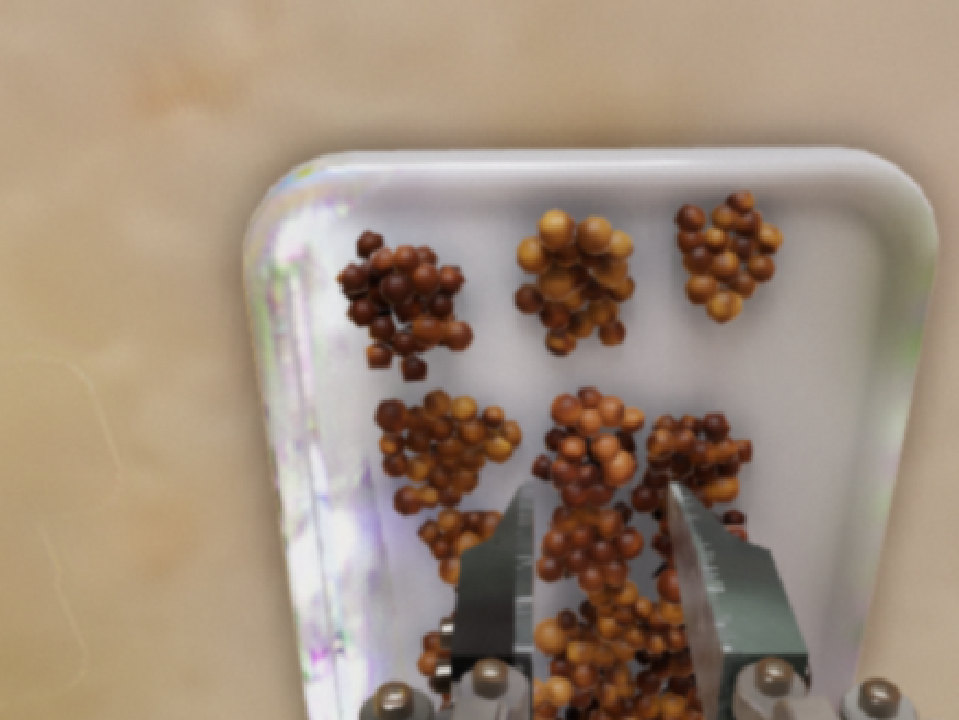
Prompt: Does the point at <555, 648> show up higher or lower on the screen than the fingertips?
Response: Lower

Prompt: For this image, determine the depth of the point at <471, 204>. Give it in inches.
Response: 7.9 in

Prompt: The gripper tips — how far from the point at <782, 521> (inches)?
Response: 2.5 in

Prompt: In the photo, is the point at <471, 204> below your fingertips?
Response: No

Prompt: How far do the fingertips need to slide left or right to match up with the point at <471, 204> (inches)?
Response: Left 1.0 in

